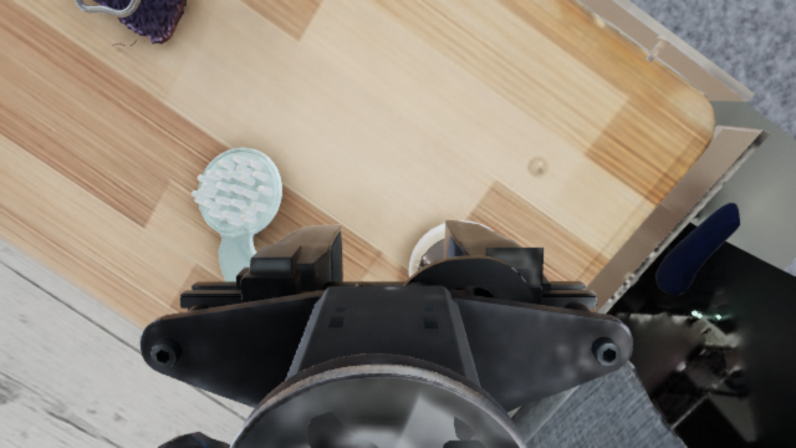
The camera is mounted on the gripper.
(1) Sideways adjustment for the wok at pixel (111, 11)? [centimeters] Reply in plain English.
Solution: The lateral offset of the wok at pixel (111, 11) from the gripper fingertips is 10.8 cm to the left.
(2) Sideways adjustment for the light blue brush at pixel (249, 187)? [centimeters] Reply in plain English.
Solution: The lateral offset of the light blue brush at pixel (249, 187) from the gripper fingertips is 6.7 cm to the left.
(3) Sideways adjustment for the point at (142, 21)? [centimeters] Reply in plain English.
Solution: The lateral offset of the point at (142, 21) from the gripper fingertips is 11.1 cm to the left.
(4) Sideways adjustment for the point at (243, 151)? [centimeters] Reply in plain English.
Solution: The lateral offset of the point at (243, 151) from the gripper fingertips is 7.1 cm to the left.
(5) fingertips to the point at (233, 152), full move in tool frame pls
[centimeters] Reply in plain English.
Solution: In the end effector's own frame, reaching the point at (233, 152) takes a move of 7.6 cm to the left, 2.5 cm up and 7.9 cm forward.
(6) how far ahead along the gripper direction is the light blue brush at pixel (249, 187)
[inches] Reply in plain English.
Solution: Along where the gripper points, the separation between its tips and the light blue brush at pixel (249, 187) is 2.8 in.
